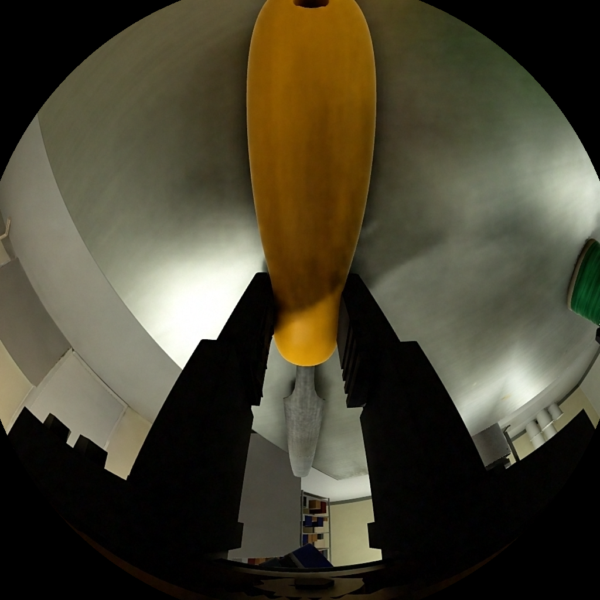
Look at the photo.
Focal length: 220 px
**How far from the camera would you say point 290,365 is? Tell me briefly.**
In this image, the depth of point 290,365 is roughly 9.5 cm.

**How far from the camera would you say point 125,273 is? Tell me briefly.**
In this image, the depth of point 125,273 is roughly 7.3 cm.

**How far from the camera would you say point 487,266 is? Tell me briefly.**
In this image, the depth of point 487,266 is roughly 6.9 cm.

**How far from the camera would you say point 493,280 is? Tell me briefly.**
In this image, the depth of point 493,280 is roughly 7.2 cm.

